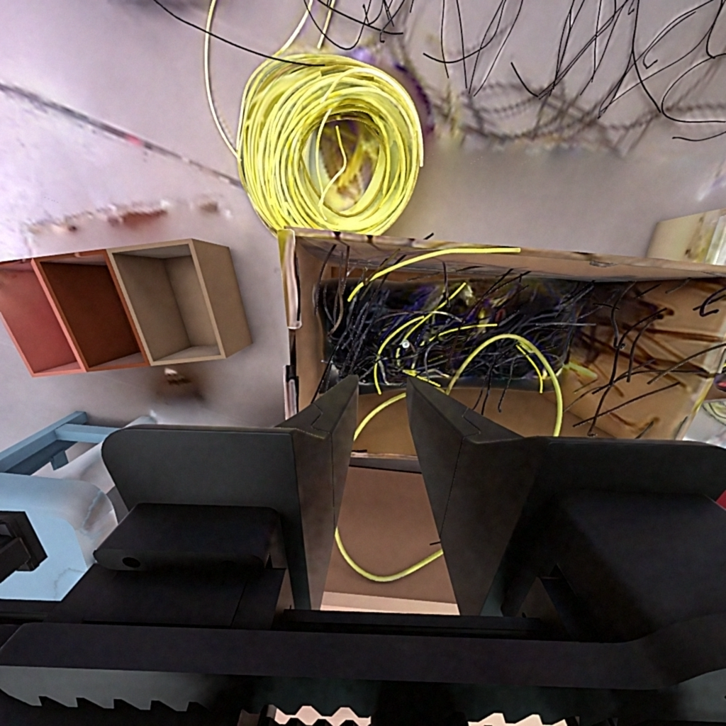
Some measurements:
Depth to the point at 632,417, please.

Around 29.2 centimetres

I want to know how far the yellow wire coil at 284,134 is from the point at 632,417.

Around 53.3 centimetres

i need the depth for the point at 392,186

Around 35.7 centimetres

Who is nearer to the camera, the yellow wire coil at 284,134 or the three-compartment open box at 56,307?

The yellow wire coil

